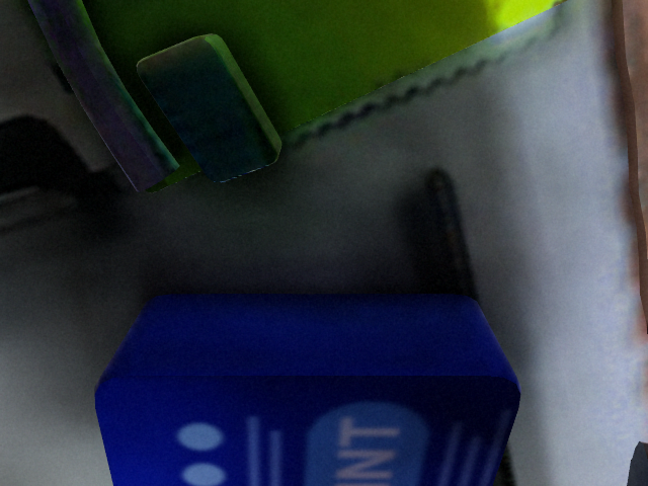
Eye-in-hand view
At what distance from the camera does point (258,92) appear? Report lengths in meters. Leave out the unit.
0.077
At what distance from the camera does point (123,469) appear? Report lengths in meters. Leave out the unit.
0.083
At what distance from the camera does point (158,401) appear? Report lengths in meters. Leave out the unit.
0.076
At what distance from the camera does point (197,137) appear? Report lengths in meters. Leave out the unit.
0.069
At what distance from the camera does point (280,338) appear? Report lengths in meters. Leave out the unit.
0.082
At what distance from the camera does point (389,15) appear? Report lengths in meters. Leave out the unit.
0.072
